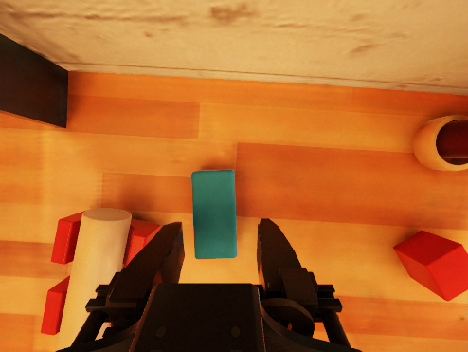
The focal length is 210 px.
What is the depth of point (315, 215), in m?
0.171
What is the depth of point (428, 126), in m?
0.159
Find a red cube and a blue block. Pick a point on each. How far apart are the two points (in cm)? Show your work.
Red cube: pixel (454, 278), depth ≈ 14.0 cm
Blue block: pixel (218, 224), depth ≈ 14.2 cm
Gap in the image plane ≈ 16.1 cm
Depth gap = 14.2 - 14.0 = 0.2 cm
Straight-line distance = √(gap in the image plane² + depth gap²) = √(16.1² + 0.2²) = 16.1 cm
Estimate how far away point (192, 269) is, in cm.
17.1
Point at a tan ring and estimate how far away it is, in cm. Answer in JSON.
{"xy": [426, 153], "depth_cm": 15.8}
